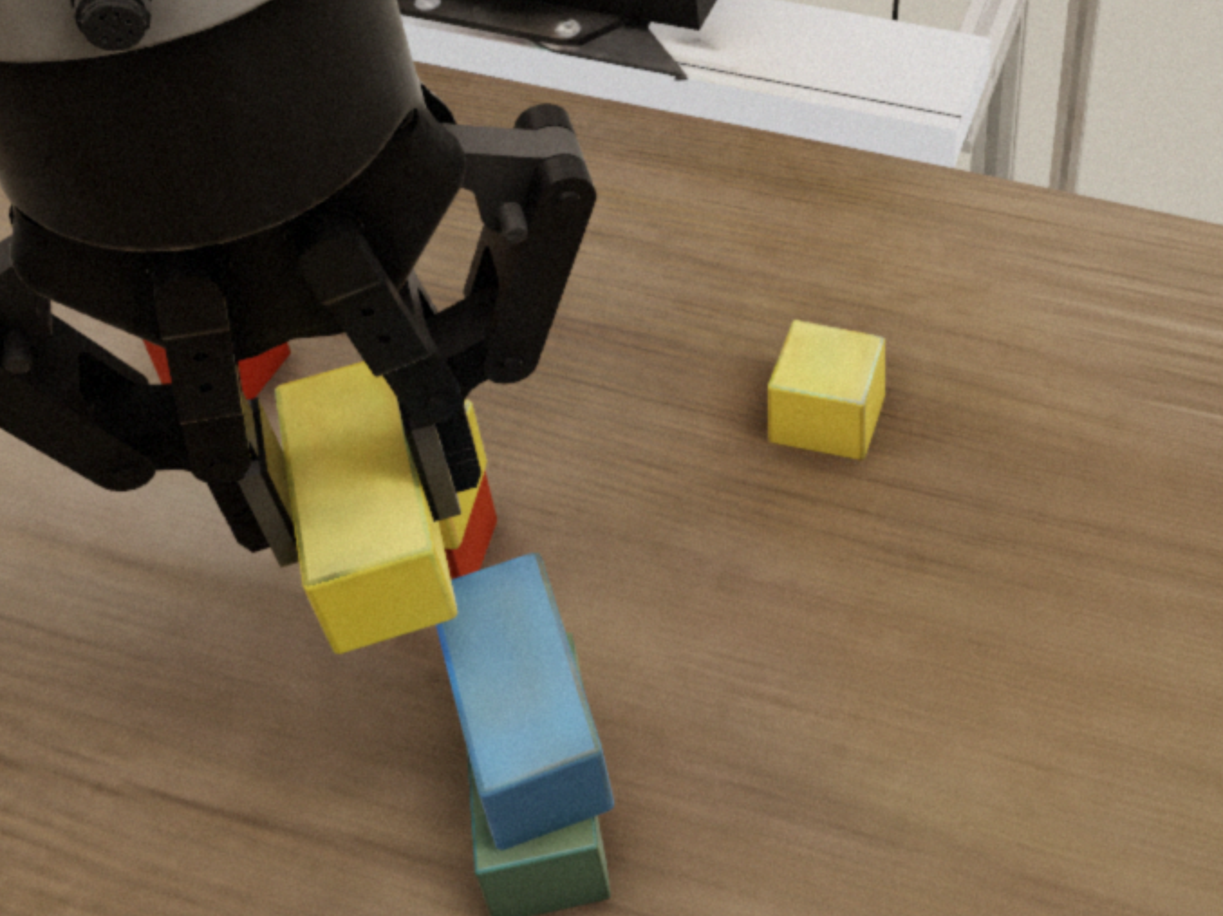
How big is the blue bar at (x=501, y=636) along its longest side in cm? 6.6
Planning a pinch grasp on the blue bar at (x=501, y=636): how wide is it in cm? 2.9
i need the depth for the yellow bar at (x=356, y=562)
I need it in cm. 36.5
